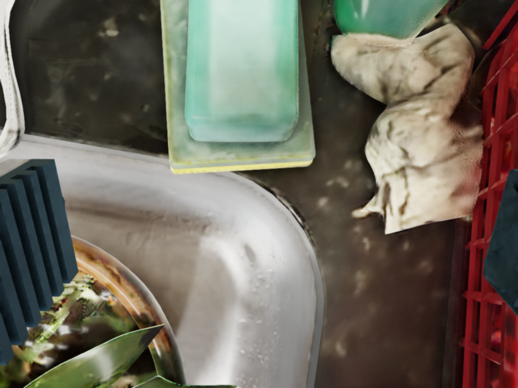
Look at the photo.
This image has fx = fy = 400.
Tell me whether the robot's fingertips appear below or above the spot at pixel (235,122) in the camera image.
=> below
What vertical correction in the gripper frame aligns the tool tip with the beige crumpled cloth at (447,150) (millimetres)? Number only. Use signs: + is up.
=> -28
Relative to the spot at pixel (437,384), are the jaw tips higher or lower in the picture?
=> higher
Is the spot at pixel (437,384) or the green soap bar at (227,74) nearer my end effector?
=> green soap bar at (227,74)
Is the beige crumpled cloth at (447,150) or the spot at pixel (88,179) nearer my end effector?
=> beige crumpled cloth at (447,150)
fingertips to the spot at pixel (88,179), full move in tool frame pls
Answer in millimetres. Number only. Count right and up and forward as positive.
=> [-147, -82, 230]
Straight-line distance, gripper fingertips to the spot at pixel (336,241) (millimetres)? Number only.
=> 169
